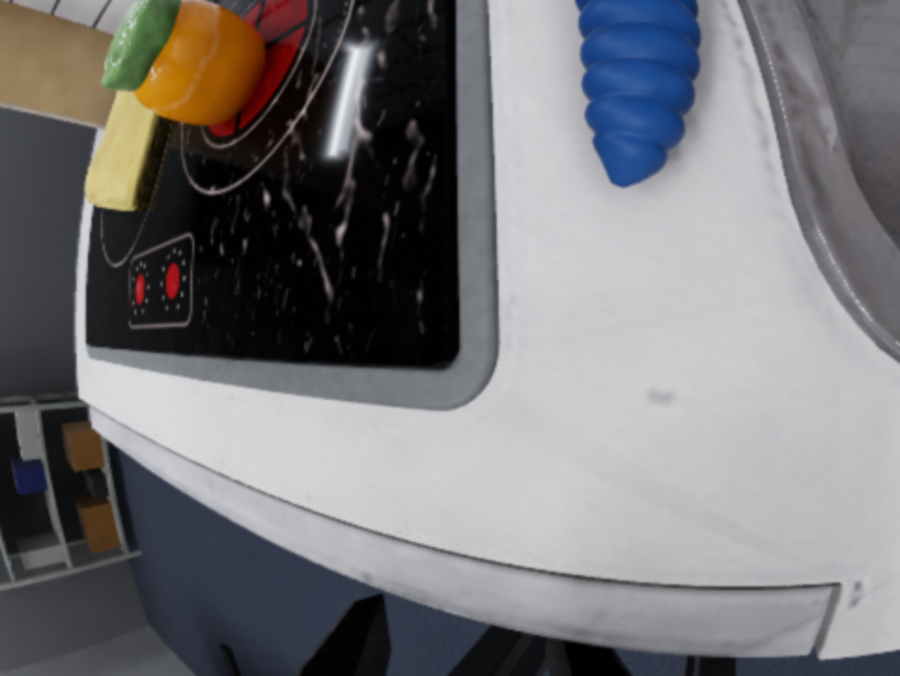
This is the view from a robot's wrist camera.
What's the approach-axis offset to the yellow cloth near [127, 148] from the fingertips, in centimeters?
Around 6.2cm forward.

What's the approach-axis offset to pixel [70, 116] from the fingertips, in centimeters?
Around 9.6cm forward.

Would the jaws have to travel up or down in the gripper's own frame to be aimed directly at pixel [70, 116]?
Move up.

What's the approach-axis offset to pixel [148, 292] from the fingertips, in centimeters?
Around 4.4cm forward.

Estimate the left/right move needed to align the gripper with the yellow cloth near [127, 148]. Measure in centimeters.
16.8cm left, more or less.

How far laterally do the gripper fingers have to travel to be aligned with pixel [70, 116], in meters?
0.276m left, roughly.

